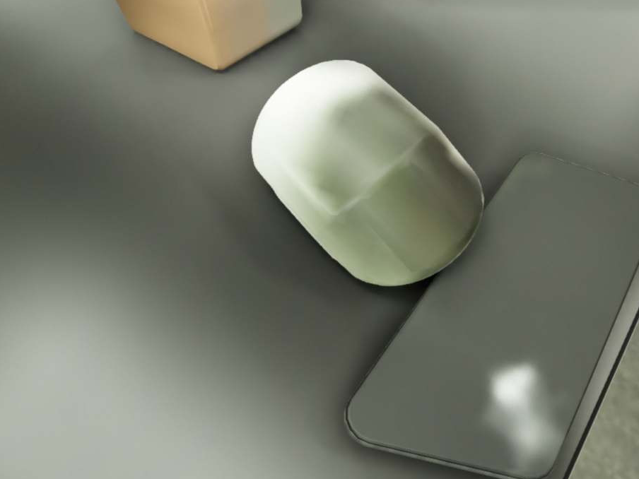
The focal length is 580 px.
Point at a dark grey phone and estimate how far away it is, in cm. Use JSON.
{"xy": [483, 317], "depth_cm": 19.5}
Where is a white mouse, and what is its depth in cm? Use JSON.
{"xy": [302, 144], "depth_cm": 19.4}
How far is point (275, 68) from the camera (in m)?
0.263
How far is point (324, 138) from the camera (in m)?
0.191
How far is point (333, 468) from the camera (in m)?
0.186
